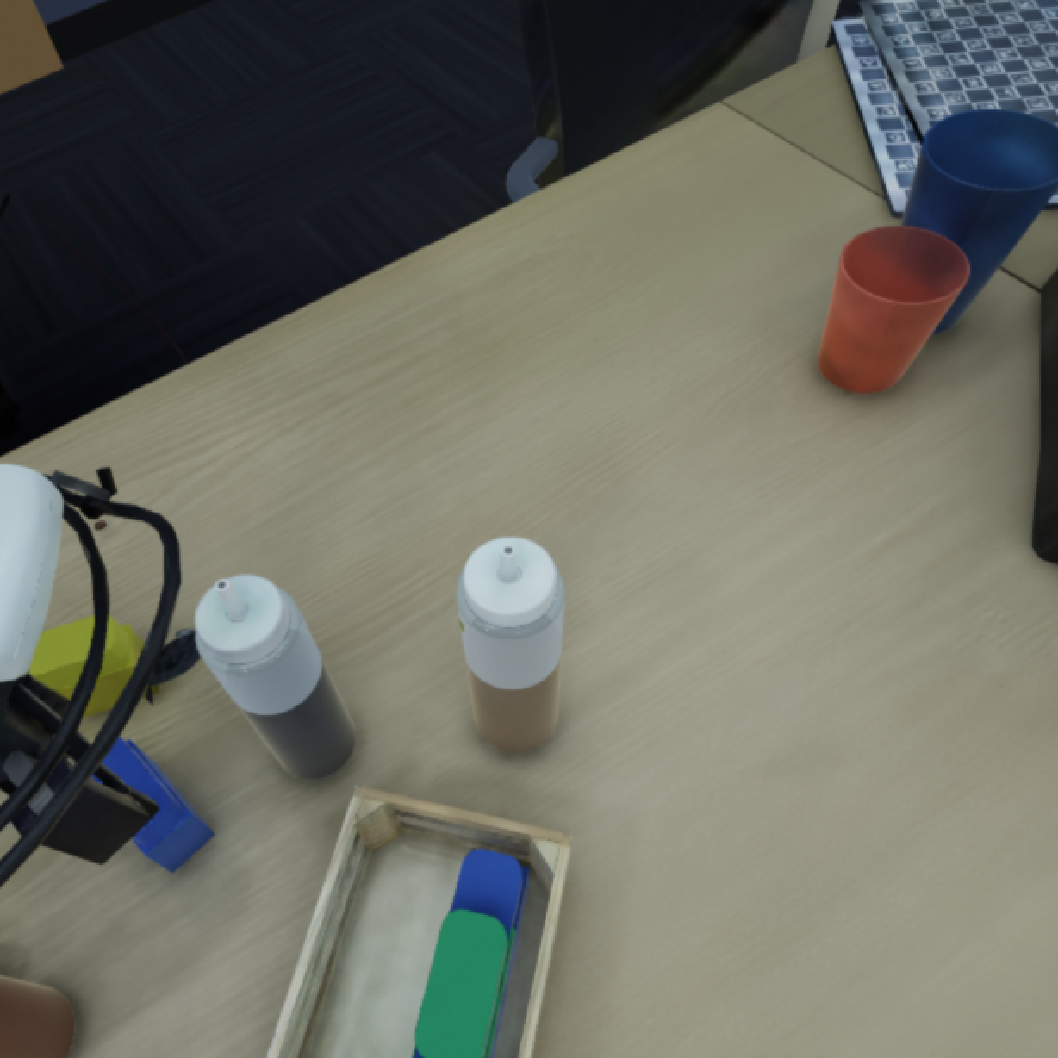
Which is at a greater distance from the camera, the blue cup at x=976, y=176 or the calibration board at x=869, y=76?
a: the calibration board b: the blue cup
a: the calibration board
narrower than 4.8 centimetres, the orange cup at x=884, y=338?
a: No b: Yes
a: No
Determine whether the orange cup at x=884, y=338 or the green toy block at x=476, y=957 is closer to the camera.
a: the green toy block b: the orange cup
a: the green toy block
